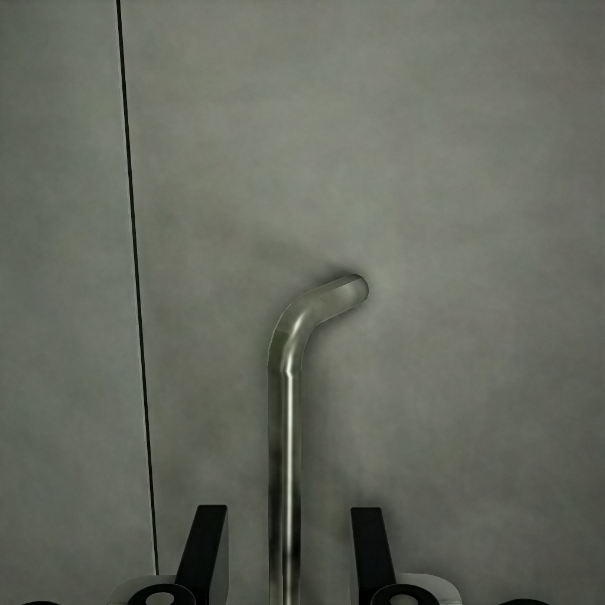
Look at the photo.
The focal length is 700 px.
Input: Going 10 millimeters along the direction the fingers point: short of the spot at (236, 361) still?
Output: yes
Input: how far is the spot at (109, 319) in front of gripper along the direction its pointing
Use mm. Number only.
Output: 54
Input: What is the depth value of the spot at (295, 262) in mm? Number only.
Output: 164
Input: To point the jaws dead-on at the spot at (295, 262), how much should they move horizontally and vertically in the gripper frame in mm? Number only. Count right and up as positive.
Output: [2, 67]
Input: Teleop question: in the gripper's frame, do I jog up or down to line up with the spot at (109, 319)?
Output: up
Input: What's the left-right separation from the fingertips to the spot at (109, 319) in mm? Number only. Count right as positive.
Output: -55
